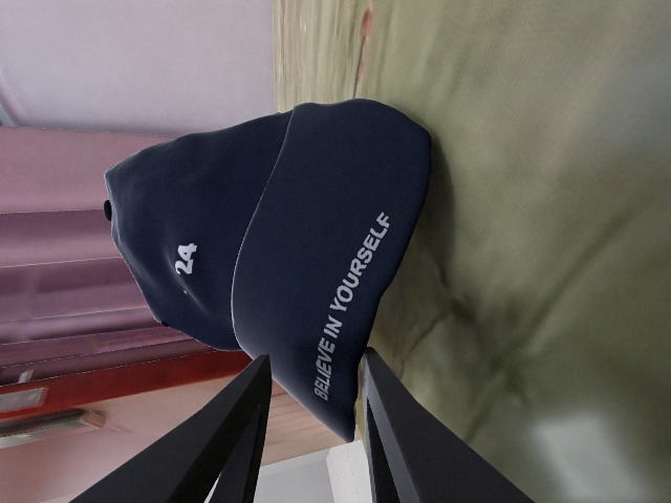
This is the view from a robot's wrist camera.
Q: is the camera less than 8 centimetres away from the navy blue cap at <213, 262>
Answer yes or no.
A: no
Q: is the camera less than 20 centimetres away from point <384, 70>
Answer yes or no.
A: yes
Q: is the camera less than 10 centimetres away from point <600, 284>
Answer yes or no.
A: yes
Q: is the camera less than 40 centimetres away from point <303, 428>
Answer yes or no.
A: no
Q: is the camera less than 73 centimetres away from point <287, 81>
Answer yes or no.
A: yes
